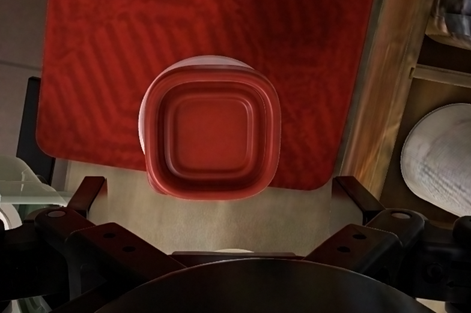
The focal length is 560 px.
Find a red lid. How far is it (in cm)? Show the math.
Location: (209, 159)
Endpoints: (143, 132), (280, 132)
Size in pixels = 280 − 143 = 137 px
Physical size ≈ 6.6 cm
Distance = focal length × physical size ÷ size in pixels = 560 × 6.6 ÷ 137 = 27.0 cm
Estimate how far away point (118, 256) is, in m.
0.12
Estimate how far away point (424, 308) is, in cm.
7.0
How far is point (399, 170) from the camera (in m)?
0.35
